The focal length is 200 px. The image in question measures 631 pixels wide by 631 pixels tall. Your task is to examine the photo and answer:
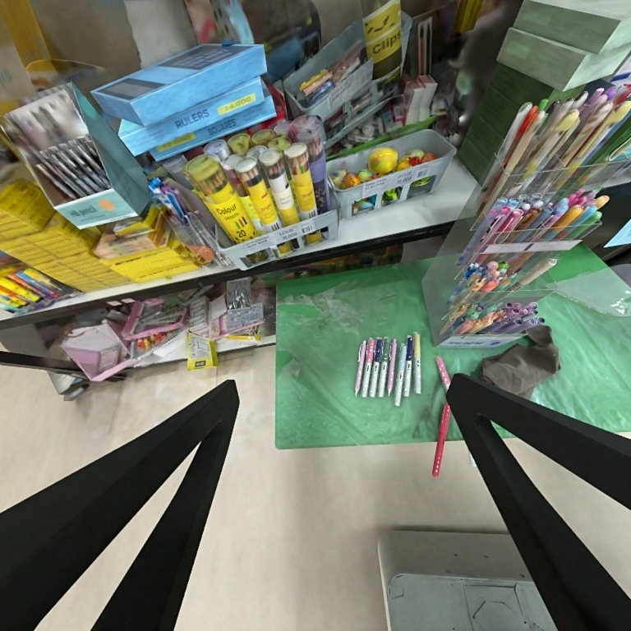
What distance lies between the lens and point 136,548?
819 mm

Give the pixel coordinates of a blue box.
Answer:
(195, 80)

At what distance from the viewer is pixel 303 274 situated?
36.72 inches

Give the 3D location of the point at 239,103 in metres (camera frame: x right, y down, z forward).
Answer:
(-0.123, -0.343, 0.316)

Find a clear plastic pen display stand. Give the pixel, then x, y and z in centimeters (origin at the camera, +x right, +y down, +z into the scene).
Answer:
(475, 240), at (25.6, -12.1, 31.4)

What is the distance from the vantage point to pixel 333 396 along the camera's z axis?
0.468 metres

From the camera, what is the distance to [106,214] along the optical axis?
0.361 metres

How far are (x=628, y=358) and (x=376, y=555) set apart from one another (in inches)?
36.39

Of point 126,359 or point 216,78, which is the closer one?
point 216,78

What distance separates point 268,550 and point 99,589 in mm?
712

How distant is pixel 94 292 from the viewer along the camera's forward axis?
1.665 feet

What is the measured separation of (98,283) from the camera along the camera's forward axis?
493 millimetres

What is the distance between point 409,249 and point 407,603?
1.229 metres

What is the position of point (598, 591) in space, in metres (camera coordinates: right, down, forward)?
(0.065, 0.064, 0.045)

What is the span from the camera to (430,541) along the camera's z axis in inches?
24.39

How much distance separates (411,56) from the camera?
483 millimetres

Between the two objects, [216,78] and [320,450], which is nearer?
[216,78]

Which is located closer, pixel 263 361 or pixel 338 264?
pixel 338 264

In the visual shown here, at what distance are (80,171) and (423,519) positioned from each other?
4.346 ft
